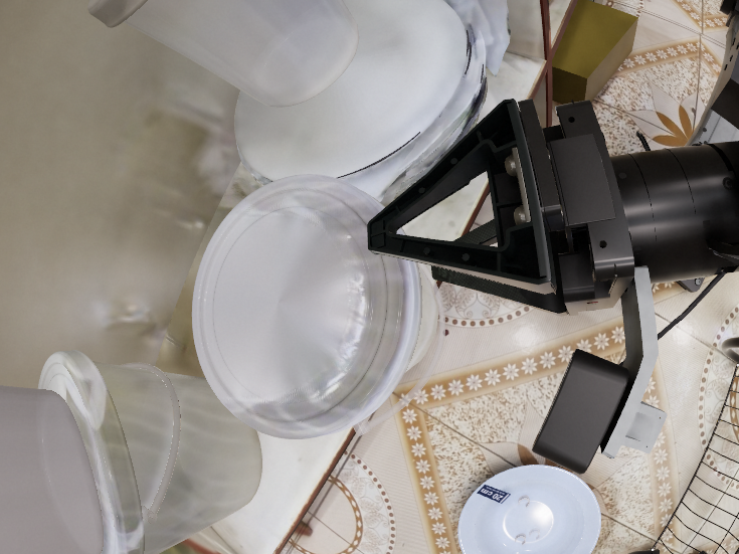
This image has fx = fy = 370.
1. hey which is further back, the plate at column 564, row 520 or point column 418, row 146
The plate at column 564, row 520
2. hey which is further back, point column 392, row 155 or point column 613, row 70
Point column 613, row 70
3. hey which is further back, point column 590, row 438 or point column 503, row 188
Point column 503, row 188
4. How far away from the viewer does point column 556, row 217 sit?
0.10 meters
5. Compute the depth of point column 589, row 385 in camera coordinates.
0.11 meters
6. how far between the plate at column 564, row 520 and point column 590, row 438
0.44 meters
